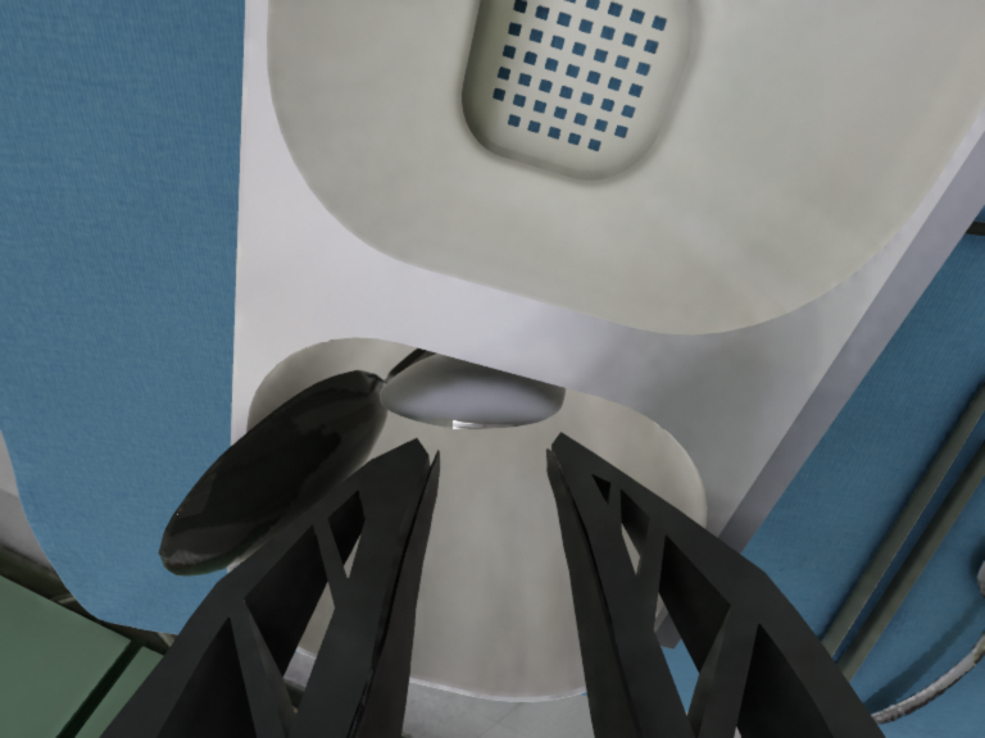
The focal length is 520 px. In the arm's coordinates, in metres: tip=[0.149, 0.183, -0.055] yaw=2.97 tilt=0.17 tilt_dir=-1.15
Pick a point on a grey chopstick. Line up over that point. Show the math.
Grey chopstick: at (870, 633)
Going straight down, the gripper lands at: (504, 380)
Gap right in the picture ≈ 0.172 m
Gap up in the picture ≈ -0.169 m
Picture right, in the arm's axes = (cos(yaw), sin(yaw)) = (cos(2.97), sin(2.97)) = (-0.985, 0.171)
Picture up, in the arm's axes = (-sin(yaw), cos(yaw)) = (-0.171, -0.985)
Move = gap right × picture right + gap up × picture up = 0.172 × (-0.985, 0.171) + (-0.169) × (-0.171, -0.985) = (-0.141, 0.196) m
New position = tip + move = (0.149, 0.183) + (-0.141, 0.196) = (0.008, 0.379) m
Distance to move = √((-0.141)² + 0.196²) = 0.241 m
Lined up to begin with (within 0.02 m)? 0.241 ≥ 0.02, so no
